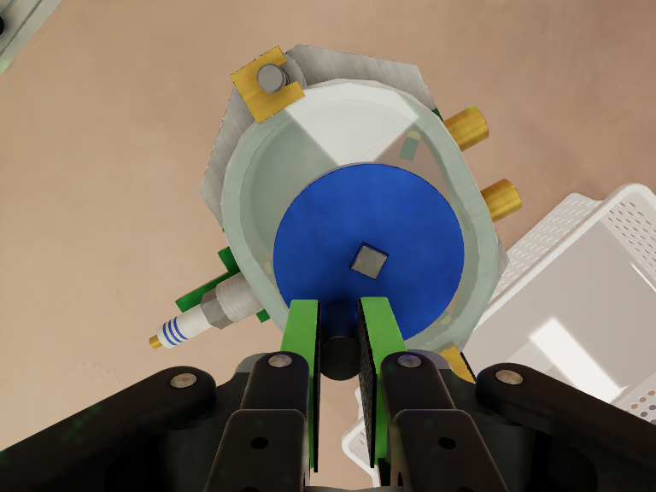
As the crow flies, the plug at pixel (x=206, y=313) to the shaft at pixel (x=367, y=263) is 8.6 centimeters.
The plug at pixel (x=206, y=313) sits 19.1 centimeters from the camera.
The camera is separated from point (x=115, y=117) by 35.4 centimeters.
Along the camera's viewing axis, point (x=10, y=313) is 39.5 centimeters out.
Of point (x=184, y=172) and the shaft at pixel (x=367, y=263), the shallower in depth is the shaft at pixel (x=367, y=263).
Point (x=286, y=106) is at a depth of 16.0 centimeters.
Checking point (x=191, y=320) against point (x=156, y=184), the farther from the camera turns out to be point (x=156, y=184).
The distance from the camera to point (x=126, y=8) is 33.5 centimeters.
